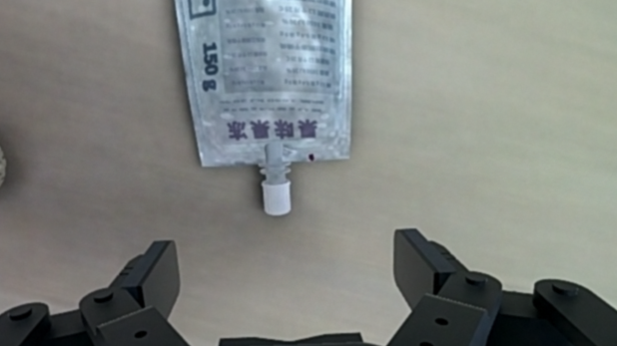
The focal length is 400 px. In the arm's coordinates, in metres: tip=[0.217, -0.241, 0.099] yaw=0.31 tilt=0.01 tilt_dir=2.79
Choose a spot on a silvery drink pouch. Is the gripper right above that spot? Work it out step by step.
Silvery drink pouch: at (272, 24)
Spot straight below the gripper: (282, 208)
Gap right in the picture: about 0.000 m
Gap up in the picture: about 0.089 m
Picture right, in the arm's axes = (cos(yaw), sin(yaw)) = (cos(0.31), sin(0.31)) = (0.952, 0.305)
Picture up, in the arm's axes = (-sin(yaw), cos(yaw)) = (-0.305, 0.952)
Move = gap right * picture right + gap up * picture up = 0.000 * (0.952, 0.305) + 0.089 * (-0.305, 0.952) = (-0.027, 0.085) m
Goal = tip + move = (0.217, -0.241) + (-0.027, 0.085) = (0.190, -0.156) m
Length of the move = sqrt((-0.027)^2 + 0.085^2) = 0.089 m
Lined up (within 0.02 m)? 0.089 >= 0.02, so no
